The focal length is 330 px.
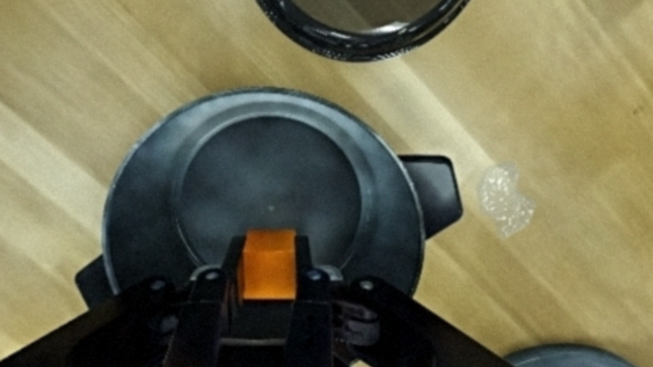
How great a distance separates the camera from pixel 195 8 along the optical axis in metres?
0.153

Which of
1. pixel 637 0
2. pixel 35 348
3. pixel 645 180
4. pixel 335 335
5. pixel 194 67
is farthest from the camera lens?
pixel 645 180

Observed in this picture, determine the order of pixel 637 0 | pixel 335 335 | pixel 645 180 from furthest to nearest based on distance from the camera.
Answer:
pixel 645 180 > pixel 637 0 > pixel 335 335

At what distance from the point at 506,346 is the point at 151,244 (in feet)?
0.729

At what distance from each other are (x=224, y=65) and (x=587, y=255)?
235 mm

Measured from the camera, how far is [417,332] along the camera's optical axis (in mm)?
97

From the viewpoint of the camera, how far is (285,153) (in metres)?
0.173

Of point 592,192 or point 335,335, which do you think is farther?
point 592,192

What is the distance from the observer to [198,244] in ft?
0.586

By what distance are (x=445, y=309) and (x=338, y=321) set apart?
11.5cm

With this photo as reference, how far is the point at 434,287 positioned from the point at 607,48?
0.155m

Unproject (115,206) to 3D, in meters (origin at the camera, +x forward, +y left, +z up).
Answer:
(0.116, 0.083, -0.009)

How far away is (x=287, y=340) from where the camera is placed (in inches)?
3.28

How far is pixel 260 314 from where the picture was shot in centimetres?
17.9

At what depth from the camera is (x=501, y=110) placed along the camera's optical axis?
186mm

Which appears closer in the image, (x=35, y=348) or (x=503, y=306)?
(x=35, y=348)

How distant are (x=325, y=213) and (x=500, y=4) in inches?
5.40

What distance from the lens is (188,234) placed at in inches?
6.95

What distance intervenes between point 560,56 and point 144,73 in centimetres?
21.5

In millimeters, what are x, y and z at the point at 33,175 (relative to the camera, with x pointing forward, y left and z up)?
(161, 164, 4)

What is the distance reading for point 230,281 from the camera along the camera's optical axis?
4.96 inches

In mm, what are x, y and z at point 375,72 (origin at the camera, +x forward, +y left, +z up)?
(173, -23, 58)
